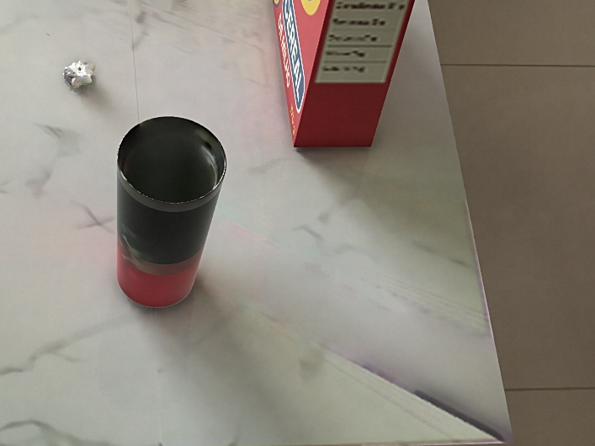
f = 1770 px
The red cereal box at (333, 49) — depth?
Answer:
1.48 m
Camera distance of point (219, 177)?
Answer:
1.37 m
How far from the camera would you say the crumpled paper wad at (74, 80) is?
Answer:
1.59 m
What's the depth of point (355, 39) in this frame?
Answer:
1.48 m
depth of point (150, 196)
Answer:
1.45 m
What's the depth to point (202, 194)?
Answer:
1.42 m
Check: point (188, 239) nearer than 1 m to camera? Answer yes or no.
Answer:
no
